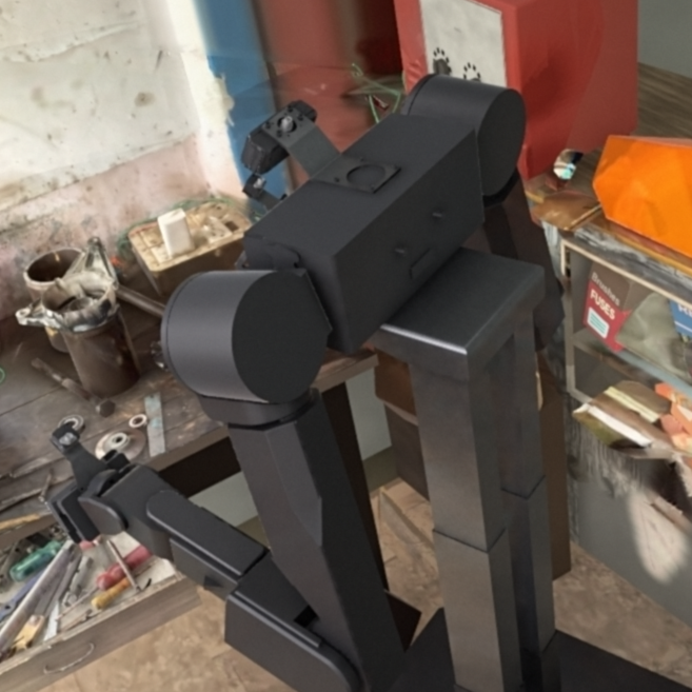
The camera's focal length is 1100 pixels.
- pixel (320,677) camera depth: 110 centimeters
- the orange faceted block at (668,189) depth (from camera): 167 centimeters
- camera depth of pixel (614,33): 174 centimeters
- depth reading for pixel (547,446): 208 centimeters
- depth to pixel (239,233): 199 centimeters
